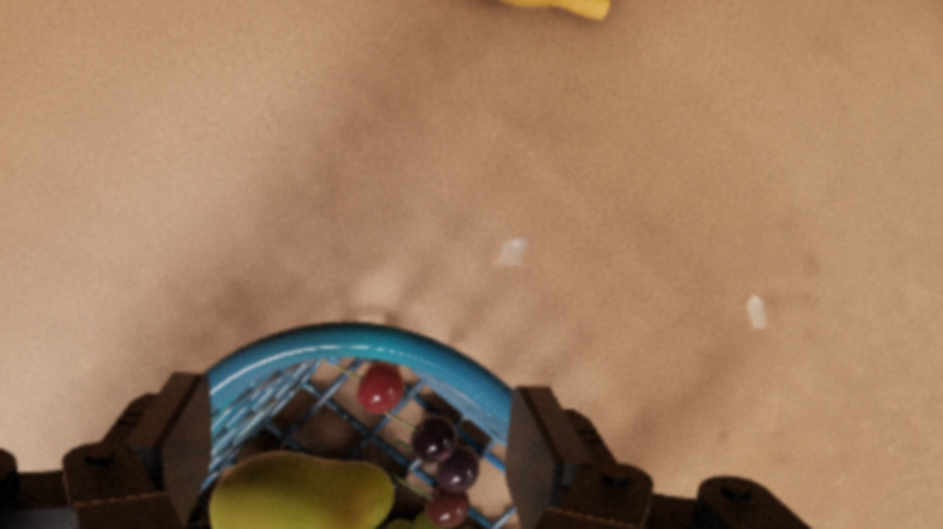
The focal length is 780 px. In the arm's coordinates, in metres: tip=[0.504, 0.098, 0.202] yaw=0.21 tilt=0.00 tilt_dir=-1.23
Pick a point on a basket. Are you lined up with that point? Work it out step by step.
Basket: pixel (282, 364)
Where the gripper would land: (367, 232)
Gap right in the image ~ -0.019 m
Gap up in the image ~ 0.000 m
Image right, in the arm's axes = (cos(yaw), sin(yaw)) = (cos(0.21), sin(0.21)) = (0.978, 0.208)
Image up, in the arm's axes = (-sin(yaw), cos(yaw)) = (-0.208, 0.978)
Move = gap right * image right + gap up * image up = -0.019 * (0.978, 0.208) + 0.000 * (-0.208, 0.978) = (-0.019, -0.004) m
Goal = tip + move = (0.504, 0.098) + (-0.019, -0.004) = (0.485, 0.094) m
Length of the move = sqrt((-0.019)**2 + (-0.004)**2) = 0.019 m
Lined up (within 0.02 m)? 0.019 < 0.02, so yes
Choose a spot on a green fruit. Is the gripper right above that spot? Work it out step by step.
Green fruit: pixel (260, 497)
Where the gripper would land: (367, 232)
Gap right in the image ~ -0.040 m
Gap up in the image ~ -0.107 m
Image right, in the arm's axes = (cos(yaw), sin(yaw)) = (cos(0.21), sin(0.21)) = (0.978, 0.208)
Image up, in the arm's axes = (-sin(yaw), cos(yaw)) = (-0.208, 0.978)
Move = gap right * image right + gap up * image up = -0.040 * (0.978, 0.208) + (-0.107) * (-0.208, 0.978) = (-0.017, -0.113) m
Goal = tip + move = (0.504, 0.098) + (-0.017, -0.113) = (0.487, -0.015) m
Length of the move = sqrt((-0.017)**2 + (-0.113)**2) = 0.114 m
Lined up (within 0.02 m)? 0.114 >= 0.02, so no
